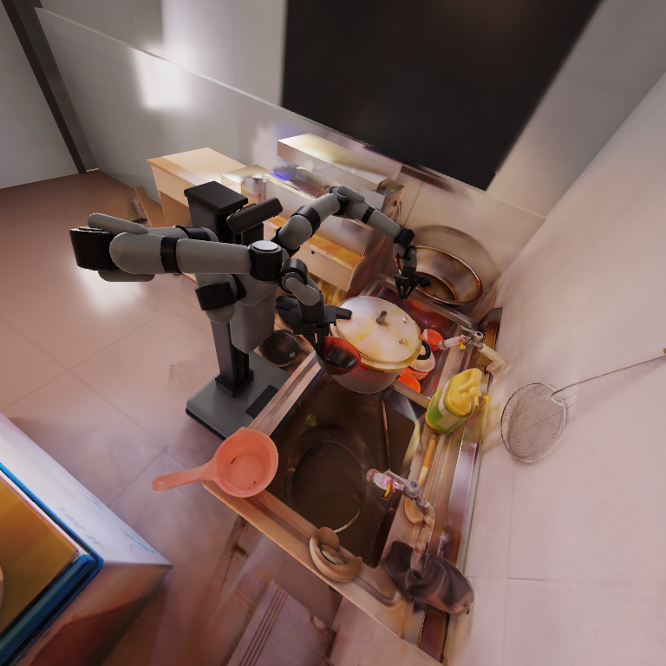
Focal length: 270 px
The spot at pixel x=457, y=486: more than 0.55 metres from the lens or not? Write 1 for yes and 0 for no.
1
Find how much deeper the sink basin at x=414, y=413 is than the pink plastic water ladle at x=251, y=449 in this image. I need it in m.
Approximately 0.268 metres
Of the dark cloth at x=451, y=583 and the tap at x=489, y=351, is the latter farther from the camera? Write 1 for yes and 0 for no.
1
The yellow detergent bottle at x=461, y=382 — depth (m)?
Approximately 0.860 metres
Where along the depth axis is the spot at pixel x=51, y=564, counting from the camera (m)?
Approximately 0.514 metres
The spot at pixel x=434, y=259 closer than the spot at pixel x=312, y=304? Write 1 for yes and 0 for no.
0
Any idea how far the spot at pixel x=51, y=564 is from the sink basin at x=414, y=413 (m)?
Approximately 0.987 metres
